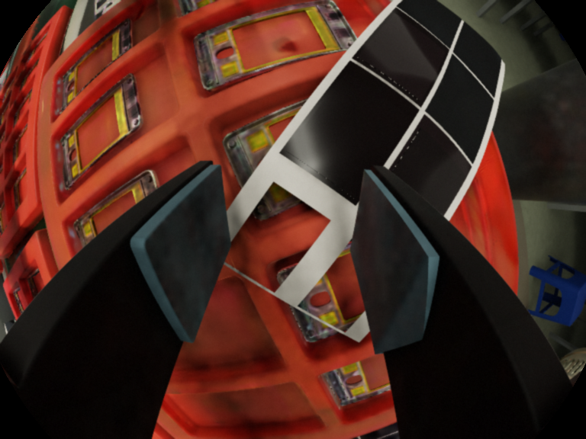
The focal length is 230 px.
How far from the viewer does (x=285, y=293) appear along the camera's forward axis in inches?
4.04

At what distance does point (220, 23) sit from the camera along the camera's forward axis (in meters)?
0.10

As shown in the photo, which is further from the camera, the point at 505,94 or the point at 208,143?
the point at 505,94

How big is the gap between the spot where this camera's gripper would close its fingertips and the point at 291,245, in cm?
3.7

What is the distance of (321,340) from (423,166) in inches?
4.34

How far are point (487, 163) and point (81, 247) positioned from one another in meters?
0.28

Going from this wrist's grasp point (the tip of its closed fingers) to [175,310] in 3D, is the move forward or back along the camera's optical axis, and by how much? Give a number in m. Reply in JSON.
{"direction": "back", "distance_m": 0.031}

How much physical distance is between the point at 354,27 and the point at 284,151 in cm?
10.5

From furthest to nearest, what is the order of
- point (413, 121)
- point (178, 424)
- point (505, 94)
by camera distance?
1. point (505, 94)
2. point (178, 424)
3. point (413, 121)

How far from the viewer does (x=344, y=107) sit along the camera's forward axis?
89 millimetres

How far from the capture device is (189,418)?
0.13 metres

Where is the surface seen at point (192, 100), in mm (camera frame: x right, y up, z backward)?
(-51, 61, -96)

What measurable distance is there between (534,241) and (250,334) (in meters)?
1.86

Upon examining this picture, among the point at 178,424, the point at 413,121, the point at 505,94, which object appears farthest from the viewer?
the point at 505,94

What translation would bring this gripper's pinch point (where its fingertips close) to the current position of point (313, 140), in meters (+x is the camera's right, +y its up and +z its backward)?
(0.010, 0.031, -0.024)

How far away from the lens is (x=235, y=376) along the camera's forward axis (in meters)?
0.11

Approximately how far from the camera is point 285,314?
10.7 cm

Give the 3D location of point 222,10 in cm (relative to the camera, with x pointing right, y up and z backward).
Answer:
(-4.4, 12.9, -9.1)

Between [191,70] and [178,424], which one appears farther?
[178,424]

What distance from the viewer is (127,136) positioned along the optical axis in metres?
0.11

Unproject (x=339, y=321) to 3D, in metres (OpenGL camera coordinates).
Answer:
(0.027, -0.058, -0.118)

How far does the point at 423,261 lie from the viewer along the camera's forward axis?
2.8 centimetres

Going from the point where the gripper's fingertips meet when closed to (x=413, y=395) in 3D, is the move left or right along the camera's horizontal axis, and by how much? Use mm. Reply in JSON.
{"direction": "right", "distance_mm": 21}

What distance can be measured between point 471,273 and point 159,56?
0.595ft

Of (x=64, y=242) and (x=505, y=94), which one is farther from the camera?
(x=505, y=94)

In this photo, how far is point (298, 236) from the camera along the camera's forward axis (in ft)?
0.33

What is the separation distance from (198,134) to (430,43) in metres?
0.14
